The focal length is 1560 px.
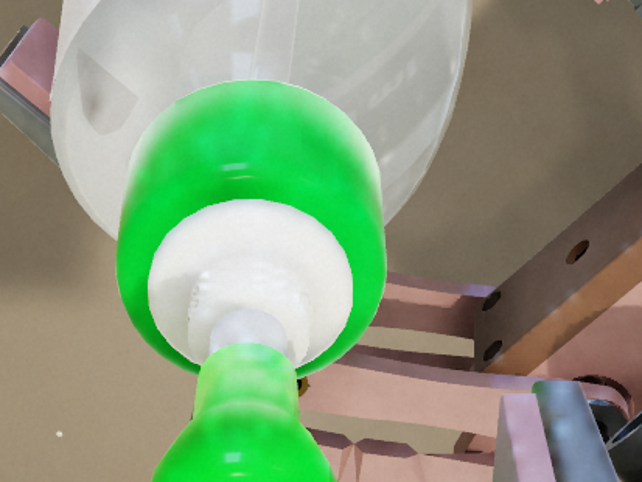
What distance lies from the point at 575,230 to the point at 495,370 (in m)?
0.027

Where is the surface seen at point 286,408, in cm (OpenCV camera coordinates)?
(-0.3, 1.5, 14.0)

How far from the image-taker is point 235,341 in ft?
0.483

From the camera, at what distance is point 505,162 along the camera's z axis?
35.6 centimetres

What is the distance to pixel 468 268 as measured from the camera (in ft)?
1.219

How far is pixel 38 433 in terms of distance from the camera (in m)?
0.397

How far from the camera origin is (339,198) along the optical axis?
15.6cm

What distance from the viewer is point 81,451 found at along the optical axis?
40.1 cm

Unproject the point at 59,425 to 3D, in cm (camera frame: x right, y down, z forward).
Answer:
(-6.6, 4.7, 39.6)

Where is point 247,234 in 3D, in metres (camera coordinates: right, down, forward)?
(-0.007, -0.001, 0.154)

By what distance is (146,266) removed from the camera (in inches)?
6.28

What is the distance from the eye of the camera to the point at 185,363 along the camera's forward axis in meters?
0.167

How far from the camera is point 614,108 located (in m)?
0.348

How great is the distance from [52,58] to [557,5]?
0.443ft
